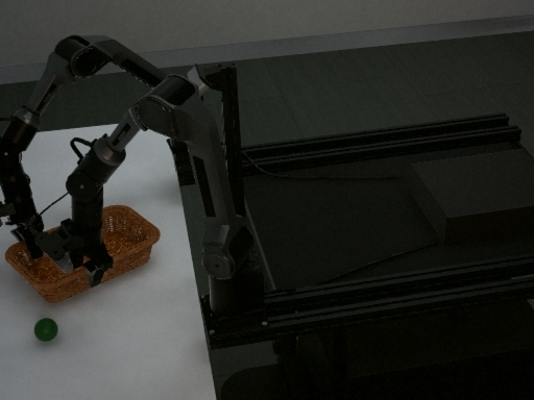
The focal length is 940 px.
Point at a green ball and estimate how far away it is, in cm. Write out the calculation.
Location: (44, 329)
Edges: (33, 329), (58, 329)
Apparent span = 58 - 33 = 25 px
Physical span ≈ 4.5 cm
Distance from the camera = focal length * physical span / apparent span = 940 * 4.5 / 25 = 169.2 cm
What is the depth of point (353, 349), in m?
2.059
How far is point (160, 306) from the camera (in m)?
1.862
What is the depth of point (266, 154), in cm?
226.5
